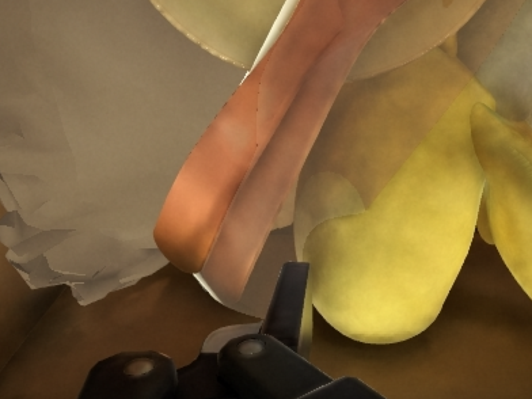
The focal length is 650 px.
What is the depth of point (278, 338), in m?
0.12
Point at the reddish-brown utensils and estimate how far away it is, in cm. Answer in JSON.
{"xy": [407, 41], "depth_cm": 12.6}
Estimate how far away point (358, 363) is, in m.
0.18
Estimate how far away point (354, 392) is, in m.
0.10
